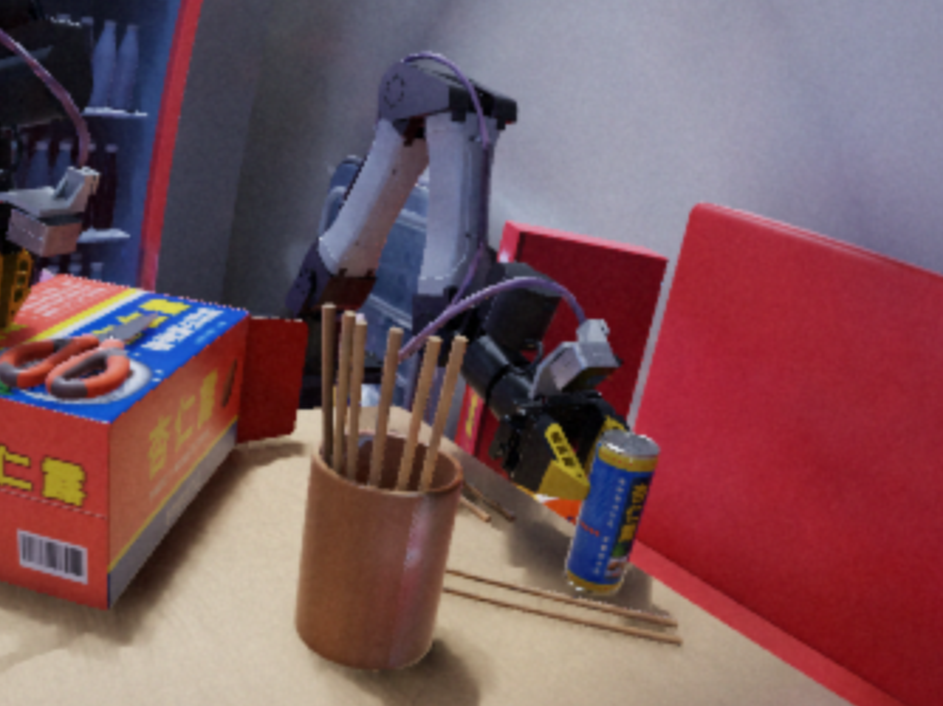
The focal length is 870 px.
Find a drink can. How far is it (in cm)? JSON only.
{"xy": [616, 467], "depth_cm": 67.8}
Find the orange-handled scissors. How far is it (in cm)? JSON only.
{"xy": [60, 371], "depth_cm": 49.4}
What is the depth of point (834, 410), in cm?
126.1
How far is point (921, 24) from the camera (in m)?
1.279
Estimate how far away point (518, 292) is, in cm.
75.6
